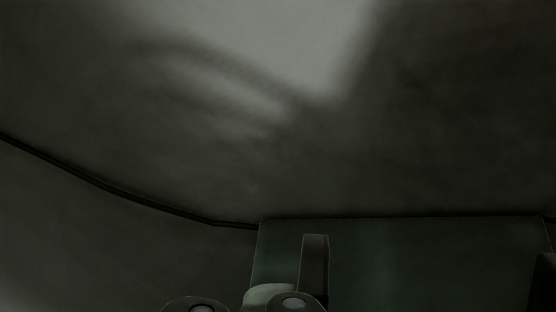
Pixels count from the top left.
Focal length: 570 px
Still short of the keyboard cable located at 35,151 after the jaws advance 10 cm straight ahead?
Options: No | Yes
Answer:
No
For alignment with the keyboard cable located at 35,151, is a rightward move of the end effector required?
Options: Yes | No
Answer:
No
How far am I from pixel 329,176, measured at the fingertips?
Options: 13 cm | 7 cm
Answer:
7 cm
Align with pixel 81,228: left or right?
Options: left | right
Answer:
left
